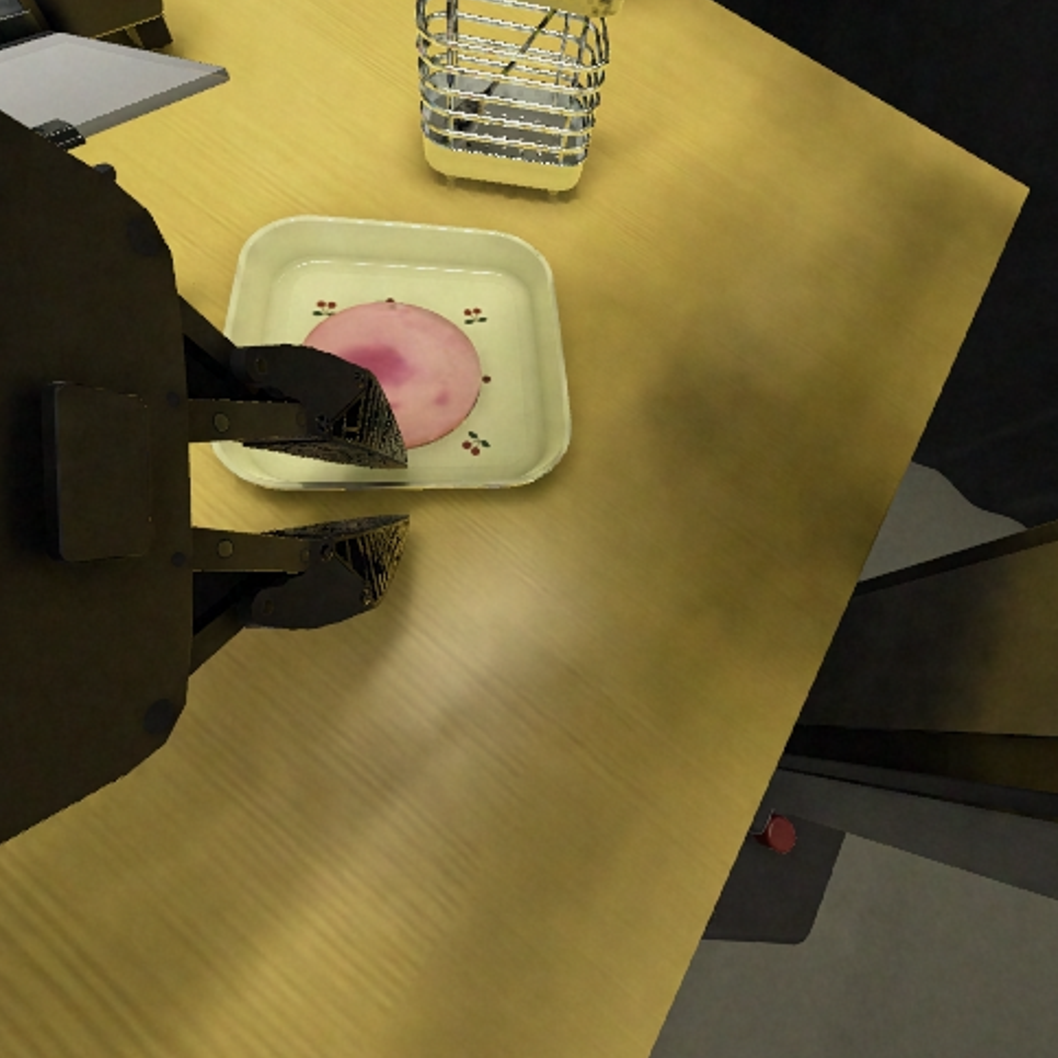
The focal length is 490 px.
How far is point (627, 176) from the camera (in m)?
0.339
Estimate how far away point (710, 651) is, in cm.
22.1
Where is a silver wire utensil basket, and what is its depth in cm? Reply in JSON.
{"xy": [542, 119], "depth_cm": 32.9}
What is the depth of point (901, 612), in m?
0.294
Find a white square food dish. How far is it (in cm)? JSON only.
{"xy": [507, 443], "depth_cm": 24.1}
